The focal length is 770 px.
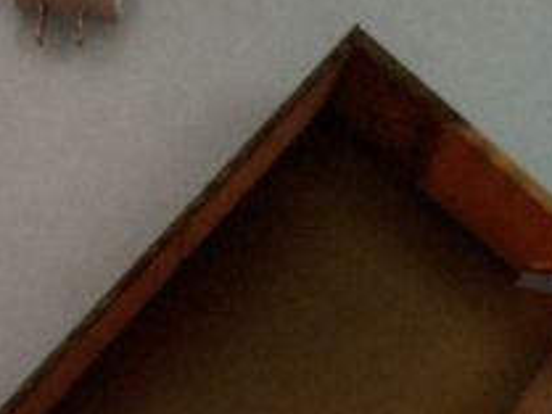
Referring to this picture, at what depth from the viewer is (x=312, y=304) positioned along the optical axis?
273 mm

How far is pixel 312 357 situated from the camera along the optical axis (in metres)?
0.269

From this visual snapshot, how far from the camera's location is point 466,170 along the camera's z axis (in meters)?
0.252

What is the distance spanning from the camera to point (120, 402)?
258mm

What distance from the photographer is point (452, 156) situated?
0.826 feet

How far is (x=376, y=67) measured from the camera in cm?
24.3

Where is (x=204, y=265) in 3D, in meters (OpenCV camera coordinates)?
(-0.024, 0.021, 0.273)

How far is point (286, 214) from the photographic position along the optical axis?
28.1 cm

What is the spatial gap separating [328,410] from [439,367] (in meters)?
0.044

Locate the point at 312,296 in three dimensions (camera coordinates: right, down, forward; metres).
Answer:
(0.014, 0.032, 0.274)

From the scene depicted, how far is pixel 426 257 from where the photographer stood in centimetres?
28.3

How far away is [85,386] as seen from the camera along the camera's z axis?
258mm

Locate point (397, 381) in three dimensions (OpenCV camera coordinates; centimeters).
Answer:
(4.4, 6.3, 27.0)

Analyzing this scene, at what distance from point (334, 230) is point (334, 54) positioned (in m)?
0.070
